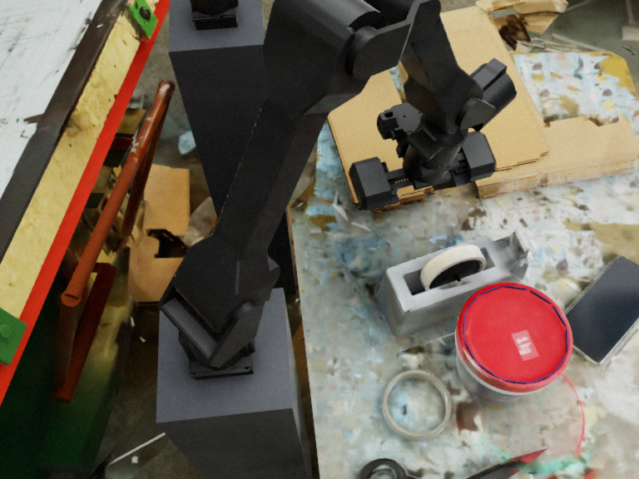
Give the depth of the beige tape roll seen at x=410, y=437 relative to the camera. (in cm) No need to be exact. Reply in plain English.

Depth: 78 cm.

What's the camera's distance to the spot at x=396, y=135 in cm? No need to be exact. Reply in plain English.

About 81 cm from the camera.

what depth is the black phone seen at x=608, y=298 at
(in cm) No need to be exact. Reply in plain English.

Estimated at 88 cm.

